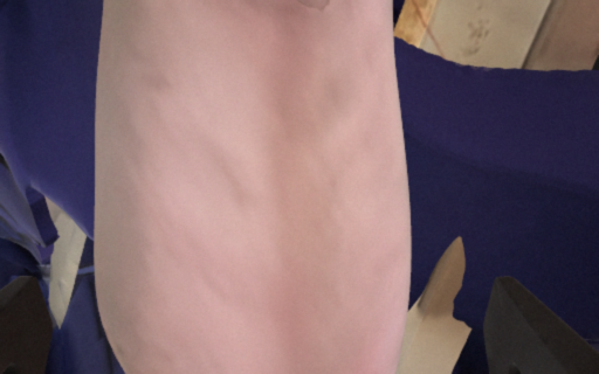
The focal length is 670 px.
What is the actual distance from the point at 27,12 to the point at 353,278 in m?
0.24

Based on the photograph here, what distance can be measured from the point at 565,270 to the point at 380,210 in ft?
0.55

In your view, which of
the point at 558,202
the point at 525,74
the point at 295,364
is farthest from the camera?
the point at 558,202

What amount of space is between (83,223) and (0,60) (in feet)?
0.32

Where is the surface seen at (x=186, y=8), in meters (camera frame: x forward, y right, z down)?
(0.116, -0.020, -0.031)

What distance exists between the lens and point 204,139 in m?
0.11

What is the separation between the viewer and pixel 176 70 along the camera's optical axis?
0.376 ft

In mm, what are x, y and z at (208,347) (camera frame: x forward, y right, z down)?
(104, -14, 25)

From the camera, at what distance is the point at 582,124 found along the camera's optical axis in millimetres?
220

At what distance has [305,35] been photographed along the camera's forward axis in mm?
107

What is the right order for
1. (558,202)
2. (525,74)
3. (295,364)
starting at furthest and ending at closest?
(558,202)
(525,74)
(295,364)

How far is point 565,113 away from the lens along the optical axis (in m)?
0.21

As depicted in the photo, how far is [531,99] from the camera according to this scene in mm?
204

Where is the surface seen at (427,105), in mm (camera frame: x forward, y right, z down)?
(195, 37, -24)

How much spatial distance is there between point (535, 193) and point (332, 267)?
14.6 cm

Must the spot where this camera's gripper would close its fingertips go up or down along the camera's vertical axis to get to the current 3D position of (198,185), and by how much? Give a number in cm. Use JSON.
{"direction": "up", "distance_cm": 2.1}

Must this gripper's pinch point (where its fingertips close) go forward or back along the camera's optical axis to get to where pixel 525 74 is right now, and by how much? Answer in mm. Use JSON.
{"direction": "forward", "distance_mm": 84}

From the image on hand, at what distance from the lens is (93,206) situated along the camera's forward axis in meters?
0.25

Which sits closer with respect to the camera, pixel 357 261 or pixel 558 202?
pixel 357 261

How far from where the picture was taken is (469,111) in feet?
0.64

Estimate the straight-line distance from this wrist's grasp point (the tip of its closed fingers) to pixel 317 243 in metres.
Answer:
0.02

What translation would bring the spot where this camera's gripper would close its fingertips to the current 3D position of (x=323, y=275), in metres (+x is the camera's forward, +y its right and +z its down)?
(-0.019, 0.010, -0.007)

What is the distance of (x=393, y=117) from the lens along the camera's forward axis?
116 mm

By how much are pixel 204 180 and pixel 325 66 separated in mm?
27

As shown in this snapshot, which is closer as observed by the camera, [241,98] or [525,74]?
[241,98]

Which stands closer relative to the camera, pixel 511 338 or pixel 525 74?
pixel 511 338

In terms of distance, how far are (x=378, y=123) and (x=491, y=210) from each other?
4.98 inches
